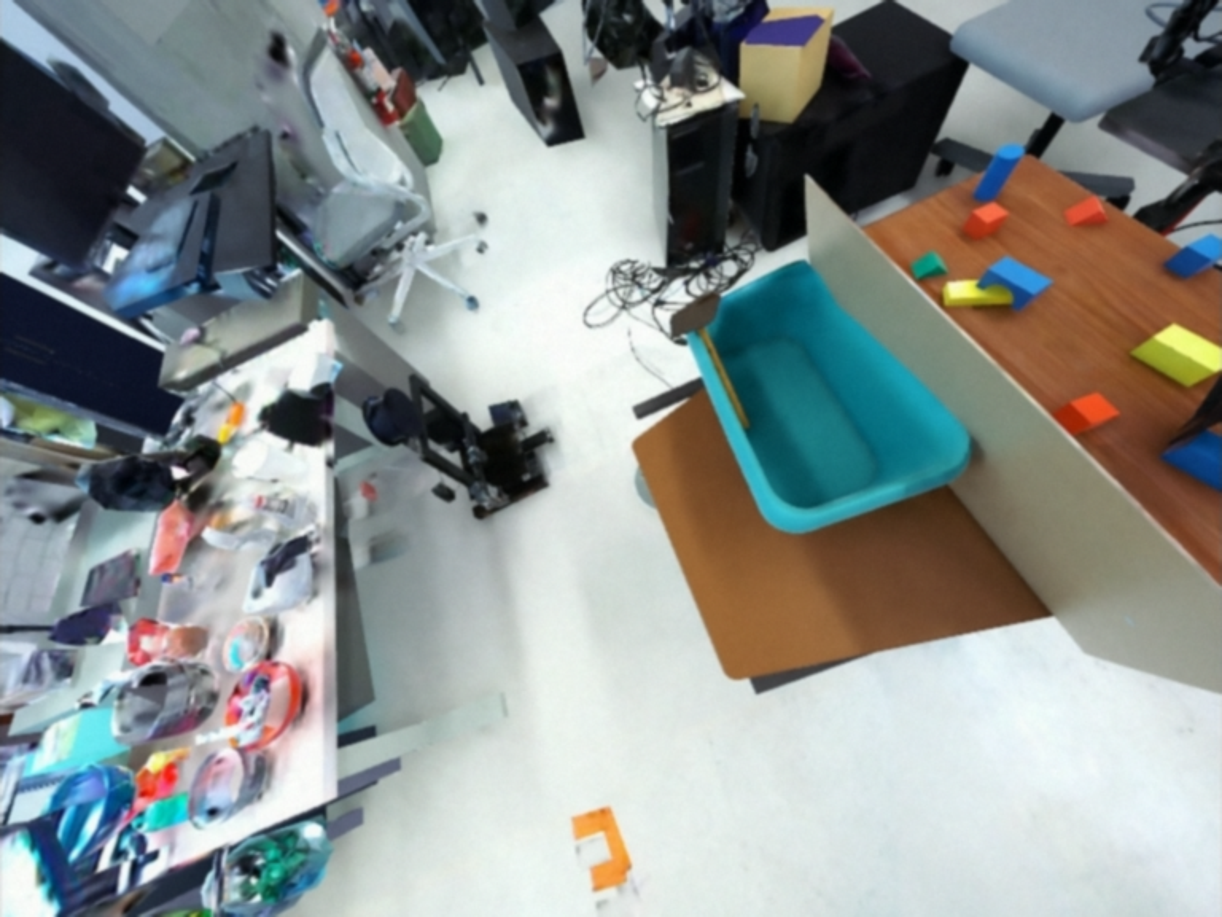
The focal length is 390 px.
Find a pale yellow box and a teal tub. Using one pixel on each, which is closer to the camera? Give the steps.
Pale yellow box: pixel (782, 88), depth ~ 119.3 cm
Teal tub: pixel (807, 419), depth ~ 66.7 cm
Compare the depths: 66.7 < 119.3
Answer: teal tub
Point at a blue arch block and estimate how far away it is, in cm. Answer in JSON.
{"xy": [1000, 273], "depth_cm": 49.5}
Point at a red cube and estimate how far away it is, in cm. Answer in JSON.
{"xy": [1103, 411], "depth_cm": 42.1}
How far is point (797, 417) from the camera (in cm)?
67.3
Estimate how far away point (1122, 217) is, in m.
0.527
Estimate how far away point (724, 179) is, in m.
1.376
